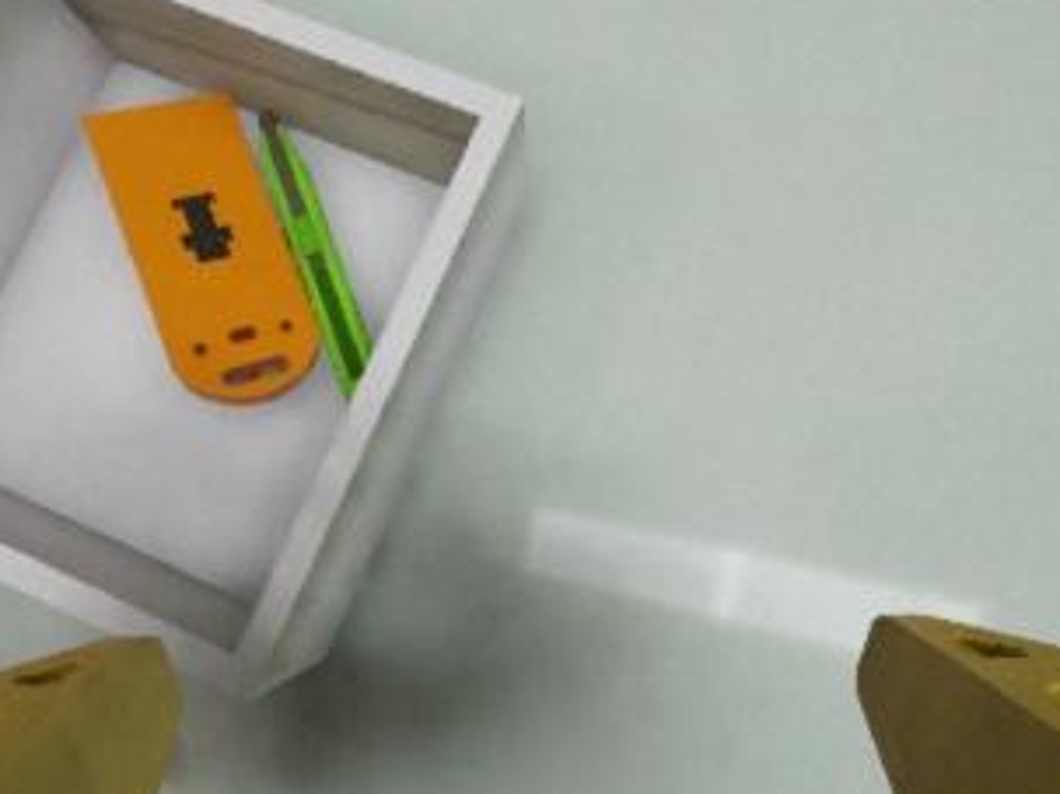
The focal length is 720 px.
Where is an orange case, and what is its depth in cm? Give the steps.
Position in the image: (180, 236)
Edge pixels: (157, 105), (265, 401)
Size in the image = sqrt((265 - 157)^2 + (401 - 105)^2) = 315 px
Actual size ≈ 10.2 cm
Distance = focal length * actual size / size in the image = 720 * 10.2 / 315 = 23.3 cm
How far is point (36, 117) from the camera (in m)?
0.228
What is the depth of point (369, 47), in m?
0.186
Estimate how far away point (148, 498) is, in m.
0.232
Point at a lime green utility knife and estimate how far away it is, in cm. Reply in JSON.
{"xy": [278, 162], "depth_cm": 23.0}
